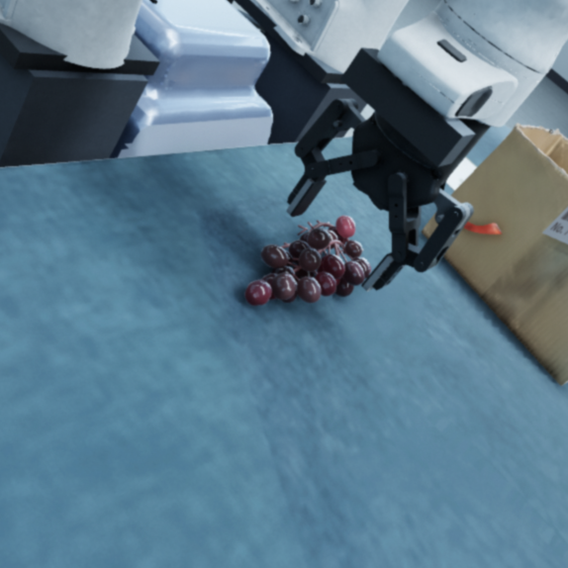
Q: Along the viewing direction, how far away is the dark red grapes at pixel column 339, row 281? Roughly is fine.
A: 0.65 meters
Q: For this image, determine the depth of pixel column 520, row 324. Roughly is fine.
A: 0.78 meters
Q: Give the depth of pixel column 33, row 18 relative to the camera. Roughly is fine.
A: 0.65 meters
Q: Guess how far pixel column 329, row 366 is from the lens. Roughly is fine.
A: 0.58 meters
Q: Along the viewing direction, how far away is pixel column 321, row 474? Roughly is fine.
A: 0.49 meters
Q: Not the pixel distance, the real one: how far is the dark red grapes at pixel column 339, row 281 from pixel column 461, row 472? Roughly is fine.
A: 0.19 meters
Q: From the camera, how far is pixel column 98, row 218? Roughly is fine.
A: 0.55 meters
